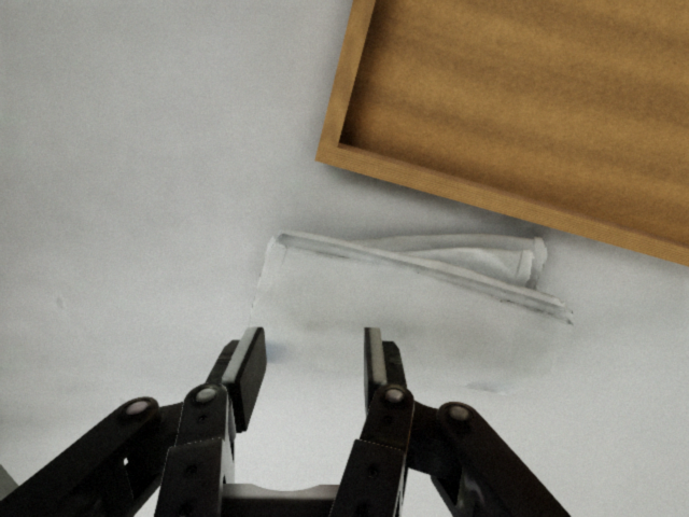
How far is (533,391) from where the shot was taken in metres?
0.25

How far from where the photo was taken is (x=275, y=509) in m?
0.08

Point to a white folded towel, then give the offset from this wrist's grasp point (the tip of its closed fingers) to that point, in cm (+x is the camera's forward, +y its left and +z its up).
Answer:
(303, 302), offset (1.7, 0.7, 1.7)

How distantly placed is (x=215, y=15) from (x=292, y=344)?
0.16 m

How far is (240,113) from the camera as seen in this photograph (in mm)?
177

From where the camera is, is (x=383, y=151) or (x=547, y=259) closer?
(x=383, y=151)

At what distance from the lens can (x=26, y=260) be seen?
0.692 ft

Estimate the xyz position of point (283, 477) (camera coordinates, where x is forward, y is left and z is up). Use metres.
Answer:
(0.286, 0.047, -0.170)

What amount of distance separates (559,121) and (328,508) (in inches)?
7.02

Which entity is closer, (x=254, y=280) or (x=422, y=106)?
(x=422, y=106)

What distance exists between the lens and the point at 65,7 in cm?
16.0

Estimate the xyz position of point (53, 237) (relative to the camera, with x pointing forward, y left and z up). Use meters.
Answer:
(0.205, 0.162, 0.012)

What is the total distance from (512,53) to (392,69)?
51mm

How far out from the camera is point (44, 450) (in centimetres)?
27.7

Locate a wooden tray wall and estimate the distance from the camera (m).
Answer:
(478, 192), 0.165 m

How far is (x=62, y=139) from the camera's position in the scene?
7.19 inches

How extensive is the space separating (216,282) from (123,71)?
0.11 metres

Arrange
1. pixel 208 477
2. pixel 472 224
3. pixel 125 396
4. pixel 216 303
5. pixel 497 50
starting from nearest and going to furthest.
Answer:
pixel 208 477
pixel 497 50
pixel 472 224
pixel 216 303
pixel 125 396

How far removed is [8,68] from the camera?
17.0 centimetres
